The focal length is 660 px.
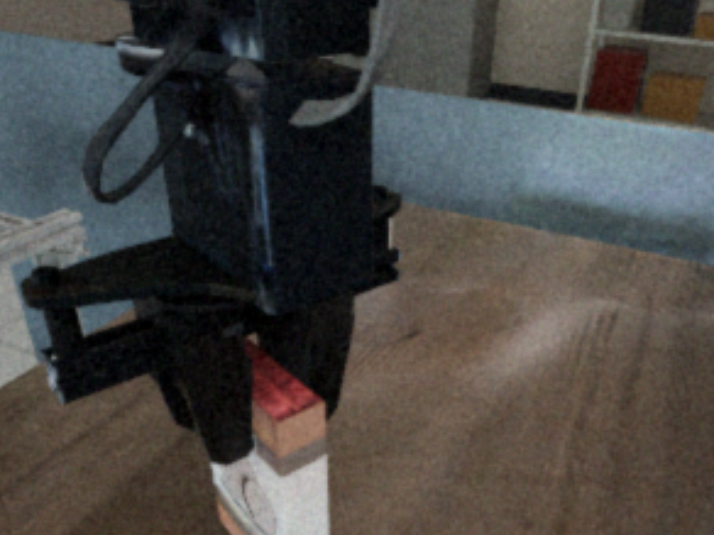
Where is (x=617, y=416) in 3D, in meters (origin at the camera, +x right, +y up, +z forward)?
(0.143, -0.082, 0.333)

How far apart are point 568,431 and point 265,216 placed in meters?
0.25

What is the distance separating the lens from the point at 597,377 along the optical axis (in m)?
0.36

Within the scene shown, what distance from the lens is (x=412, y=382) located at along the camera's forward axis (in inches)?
14.30

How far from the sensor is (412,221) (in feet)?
1.87

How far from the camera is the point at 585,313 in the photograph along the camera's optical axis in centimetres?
42.9

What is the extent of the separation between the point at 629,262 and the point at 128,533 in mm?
401

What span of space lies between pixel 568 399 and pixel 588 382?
0.88 inches

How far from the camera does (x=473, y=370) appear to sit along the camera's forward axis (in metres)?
0.37

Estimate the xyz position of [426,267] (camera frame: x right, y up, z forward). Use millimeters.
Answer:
(58, -3, 491)

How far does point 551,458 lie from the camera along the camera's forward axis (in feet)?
1.00

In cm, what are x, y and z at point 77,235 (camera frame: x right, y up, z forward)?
(-23.1, 2.3, 59.6)

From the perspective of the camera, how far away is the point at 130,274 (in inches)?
6.01

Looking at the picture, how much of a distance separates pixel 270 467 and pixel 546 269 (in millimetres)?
353

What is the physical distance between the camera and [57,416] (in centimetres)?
34.2

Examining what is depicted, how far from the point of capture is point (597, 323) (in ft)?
1.37
